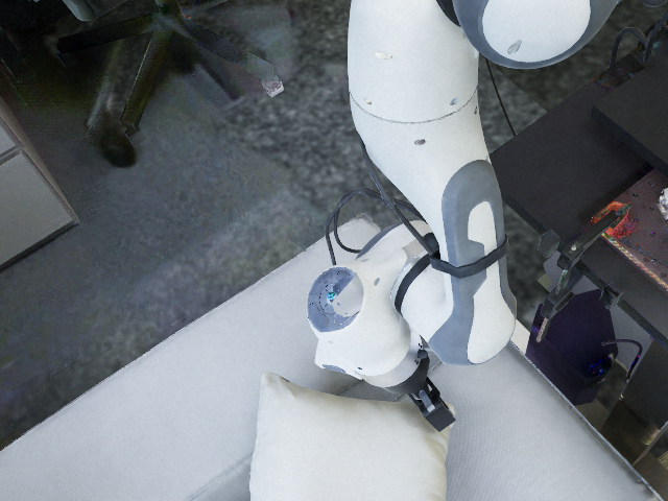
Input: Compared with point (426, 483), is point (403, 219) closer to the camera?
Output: yes
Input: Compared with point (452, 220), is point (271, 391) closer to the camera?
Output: no
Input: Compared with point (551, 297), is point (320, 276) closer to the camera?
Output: yes
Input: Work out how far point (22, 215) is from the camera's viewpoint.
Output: 70.4in
